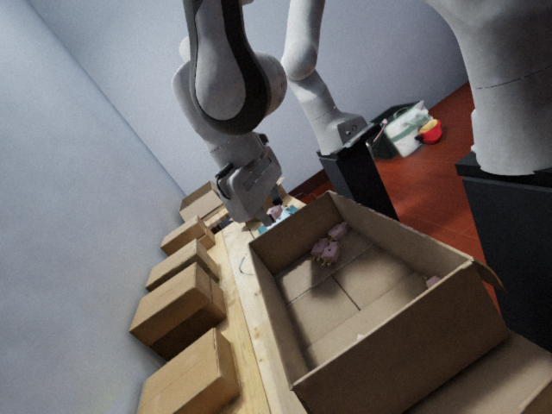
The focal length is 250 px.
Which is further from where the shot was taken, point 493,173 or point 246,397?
point 493,173

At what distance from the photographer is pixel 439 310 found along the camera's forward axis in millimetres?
228

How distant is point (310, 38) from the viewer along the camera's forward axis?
0.752 m

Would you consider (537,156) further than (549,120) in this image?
Yes

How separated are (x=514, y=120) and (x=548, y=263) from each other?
0.868 feet

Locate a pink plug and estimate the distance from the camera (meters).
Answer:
(337, 233), 0.503 meters

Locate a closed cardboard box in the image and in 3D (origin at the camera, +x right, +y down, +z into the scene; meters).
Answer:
[203, 366], at (-0.108, 0.236, 0.364)

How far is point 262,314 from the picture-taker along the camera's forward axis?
0.458 m

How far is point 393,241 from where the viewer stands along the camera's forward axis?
0.362 metres

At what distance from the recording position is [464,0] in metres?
0.321

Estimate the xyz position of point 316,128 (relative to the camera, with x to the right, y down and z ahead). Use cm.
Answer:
(15.3, -29.2, 91.9)

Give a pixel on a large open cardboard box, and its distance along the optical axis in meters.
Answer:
[297,304], 0.425 meters

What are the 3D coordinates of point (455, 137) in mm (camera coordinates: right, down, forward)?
(1256, -485, 1715)

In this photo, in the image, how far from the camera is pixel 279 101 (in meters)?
0.381

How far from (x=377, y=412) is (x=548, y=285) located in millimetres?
459

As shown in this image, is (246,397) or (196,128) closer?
(246,397)

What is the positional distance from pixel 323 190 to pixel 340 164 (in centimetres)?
123.1

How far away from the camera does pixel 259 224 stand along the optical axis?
80.7cm

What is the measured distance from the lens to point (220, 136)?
401 mm

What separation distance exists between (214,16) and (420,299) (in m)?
0.348
